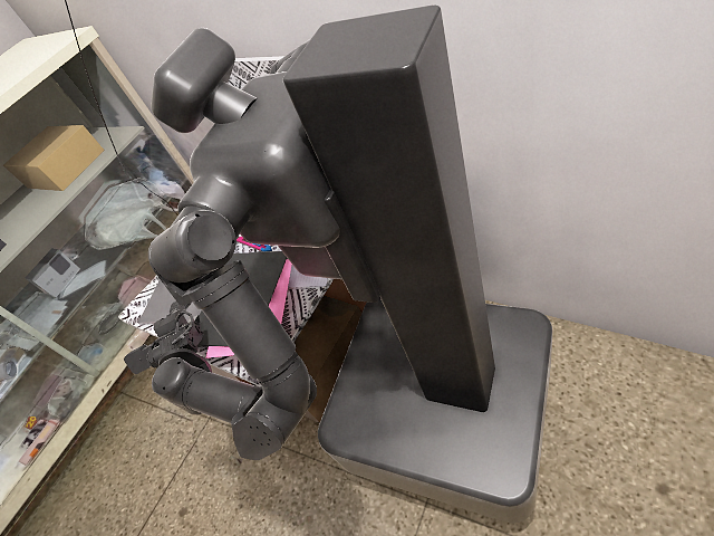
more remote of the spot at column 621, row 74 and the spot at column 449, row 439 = the spot at column 449, row 439
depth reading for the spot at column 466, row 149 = 1.30 meters
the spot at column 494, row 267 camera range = 1.67 meters
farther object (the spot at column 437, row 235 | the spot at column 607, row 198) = the spot at column 607, row 198
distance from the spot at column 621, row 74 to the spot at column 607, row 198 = 0.35 meters
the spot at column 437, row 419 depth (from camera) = 1.28 meters
